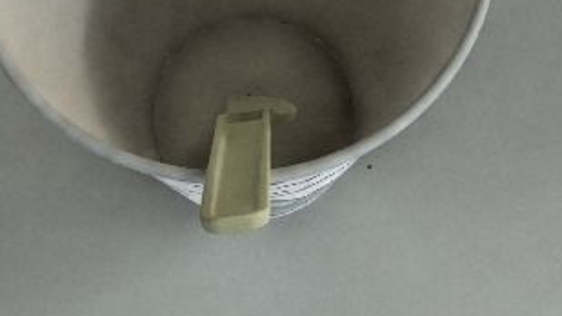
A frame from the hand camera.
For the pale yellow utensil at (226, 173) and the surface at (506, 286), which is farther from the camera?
The surface at (506, 286), it's more distant.
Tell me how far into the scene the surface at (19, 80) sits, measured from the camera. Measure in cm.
13.6 cm.
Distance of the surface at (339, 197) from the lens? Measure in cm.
Roughly 24.9 cm.
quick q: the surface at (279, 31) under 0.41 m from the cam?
yes
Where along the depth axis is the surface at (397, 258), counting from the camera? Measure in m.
Somewhere near 0.245 m.
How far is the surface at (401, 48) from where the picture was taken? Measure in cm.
Roughly 19.7 cm.
